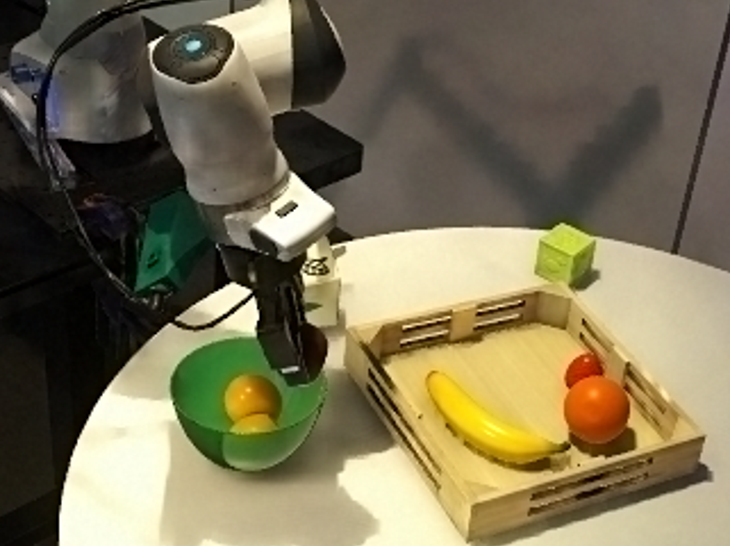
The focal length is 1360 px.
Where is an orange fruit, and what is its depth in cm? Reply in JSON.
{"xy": [592, 408], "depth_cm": 142.7}
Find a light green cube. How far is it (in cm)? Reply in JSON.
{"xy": [571, 267], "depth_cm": 168.8}
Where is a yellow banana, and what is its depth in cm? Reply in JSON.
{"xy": [469, 426], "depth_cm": 142.2}
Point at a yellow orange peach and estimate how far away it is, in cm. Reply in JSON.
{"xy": [260, 394], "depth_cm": 138.0}
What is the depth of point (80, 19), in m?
1.609
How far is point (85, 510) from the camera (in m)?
1.297
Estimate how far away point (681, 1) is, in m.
2.270
